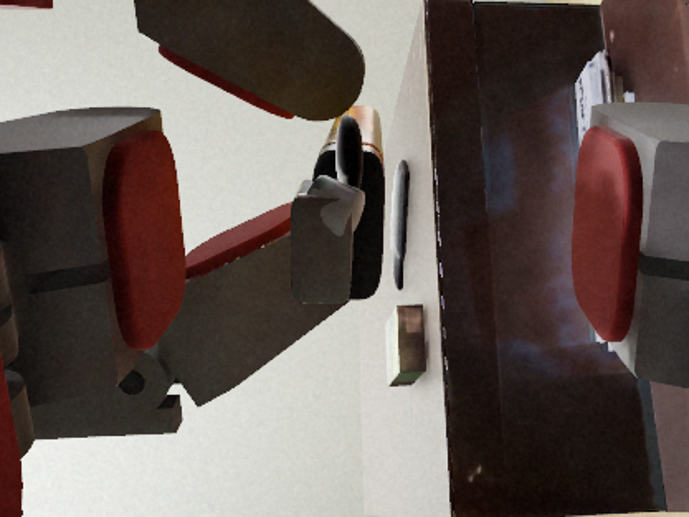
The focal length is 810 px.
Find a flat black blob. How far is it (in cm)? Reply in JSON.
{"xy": [399, 192], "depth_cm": 80.9}
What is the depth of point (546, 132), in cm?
69.2
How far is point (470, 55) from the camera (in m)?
0.700
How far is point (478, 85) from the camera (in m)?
0.695
